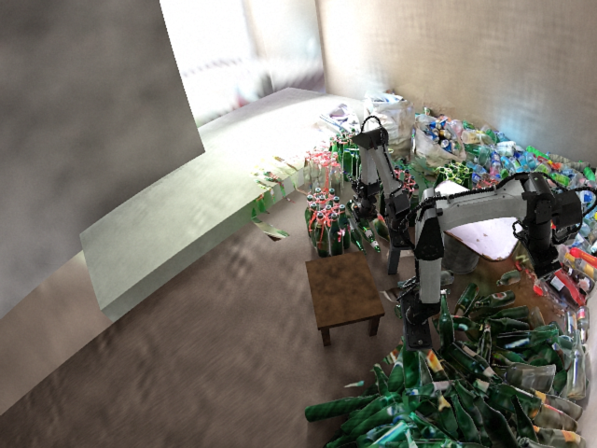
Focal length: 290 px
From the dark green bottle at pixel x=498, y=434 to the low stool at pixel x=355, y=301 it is 66.8 cm.
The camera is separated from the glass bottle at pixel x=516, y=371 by 68.2 cm.
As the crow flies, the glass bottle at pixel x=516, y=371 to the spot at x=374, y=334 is 58.1 cm.
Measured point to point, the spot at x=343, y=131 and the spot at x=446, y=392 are 158.8 cm apart.
